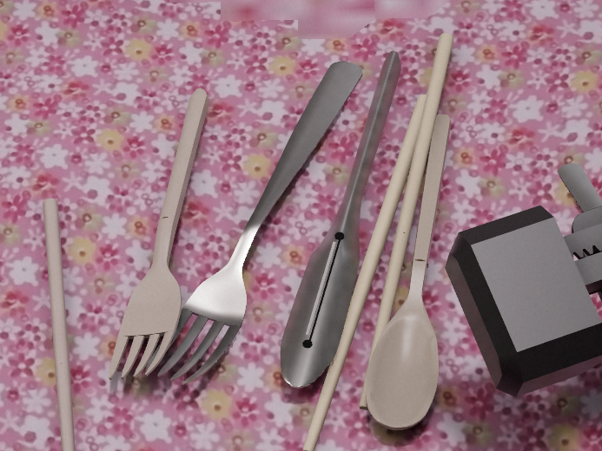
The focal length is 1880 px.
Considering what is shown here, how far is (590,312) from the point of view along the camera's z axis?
0.678 m

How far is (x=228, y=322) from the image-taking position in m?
0.791

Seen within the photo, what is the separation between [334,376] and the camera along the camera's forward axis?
0.770m

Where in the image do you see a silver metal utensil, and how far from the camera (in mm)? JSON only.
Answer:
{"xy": [325, 330], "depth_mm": 778}

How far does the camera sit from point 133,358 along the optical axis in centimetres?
77.3

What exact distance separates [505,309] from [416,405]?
9.5 cm

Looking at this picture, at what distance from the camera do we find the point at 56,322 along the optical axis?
2.594 ft

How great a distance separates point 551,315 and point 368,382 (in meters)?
0.111

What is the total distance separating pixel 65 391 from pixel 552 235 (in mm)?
215

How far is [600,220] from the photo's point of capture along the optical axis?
726mm

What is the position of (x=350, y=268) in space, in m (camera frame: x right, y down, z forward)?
(0.021, 0.018, 0.799)

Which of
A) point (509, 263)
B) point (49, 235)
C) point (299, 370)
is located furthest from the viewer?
point (49, 235)

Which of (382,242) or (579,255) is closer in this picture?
(579,255)

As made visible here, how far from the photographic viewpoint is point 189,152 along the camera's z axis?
2.745 feet

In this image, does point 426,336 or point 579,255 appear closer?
point 579,255

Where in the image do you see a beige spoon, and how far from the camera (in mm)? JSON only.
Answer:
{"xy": [406, 362], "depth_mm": 776}

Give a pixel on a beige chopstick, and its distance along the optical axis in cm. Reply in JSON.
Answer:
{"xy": [64, 425], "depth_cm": 76.2}

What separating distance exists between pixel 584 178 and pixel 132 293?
8.06 inches

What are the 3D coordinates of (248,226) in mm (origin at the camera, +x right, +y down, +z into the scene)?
(-23, 1, 809)

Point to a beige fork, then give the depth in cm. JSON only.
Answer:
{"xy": [162, 296], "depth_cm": 79.3}

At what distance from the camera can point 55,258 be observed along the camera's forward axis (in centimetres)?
81.0
